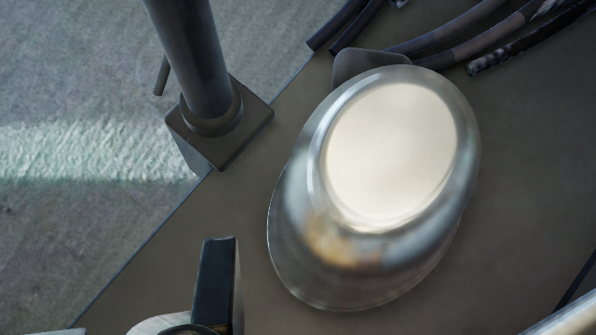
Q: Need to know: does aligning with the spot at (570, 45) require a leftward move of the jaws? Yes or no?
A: no
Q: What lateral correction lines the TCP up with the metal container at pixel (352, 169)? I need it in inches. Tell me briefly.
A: It's 0.3 in to the left.
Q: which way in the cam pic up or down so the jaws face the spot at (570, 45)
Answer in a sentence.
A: It has to go up to point at the spot at (570, 45).
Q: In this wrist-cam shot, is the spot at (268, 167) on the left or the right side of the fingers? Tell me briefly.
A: Left!
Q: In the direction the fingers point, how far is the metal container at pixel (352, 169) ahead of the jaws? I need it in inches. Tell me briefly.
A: 2.4 in from the fingertips.
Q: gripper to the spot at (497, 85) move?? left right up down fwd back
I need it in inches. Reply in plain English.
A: About 2.5 in to the right, 0.2 in up and 5.5 in forward.
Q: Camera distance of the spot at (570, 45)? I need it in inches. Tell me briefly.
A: Maybe 12.1 in.
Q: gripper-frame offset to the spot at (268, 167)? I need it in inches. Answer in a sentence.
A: It's 1.4 in to the left, 1.0 in down and 4.8 in forward.
